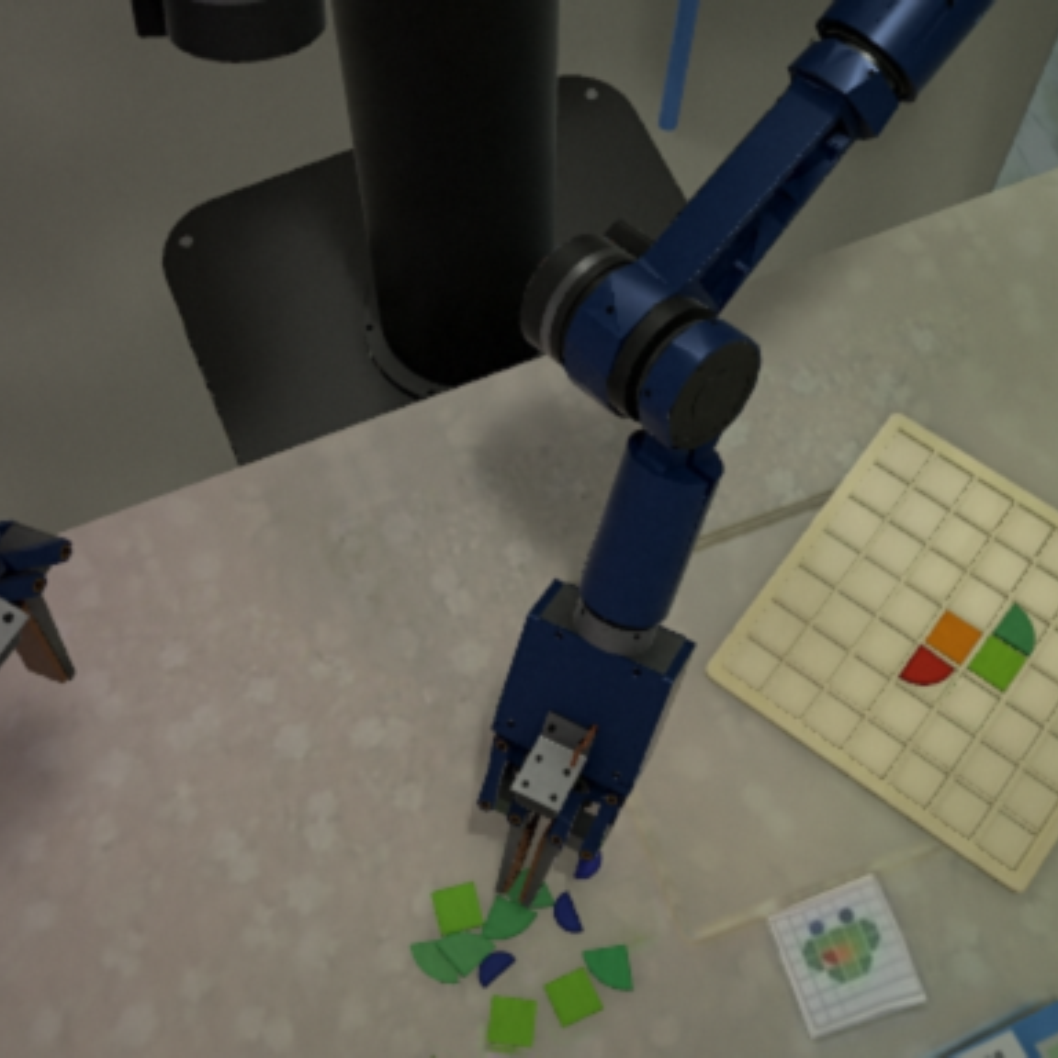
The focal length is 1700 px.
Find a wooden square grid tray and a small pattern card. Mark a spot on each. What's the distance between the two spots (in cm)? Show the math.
Wooden square grid tray: at (971, 549), depth ≈ 106.7 cm
Small pattern card: at (866, 951), depth ≈ 97.2 cm
Gap across the image ≈ 24.5 cm
Depth gap = 106.7 − 97.2 = 9.5 cm
Straight-line distance = √(gap across the image² + depth gap²) = √(24.5² + 9.5²) = 26.3 cm
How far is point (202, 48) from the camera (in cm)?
76.9
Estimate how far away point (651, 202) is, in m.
1.62
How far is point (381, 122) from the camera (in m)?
1.21
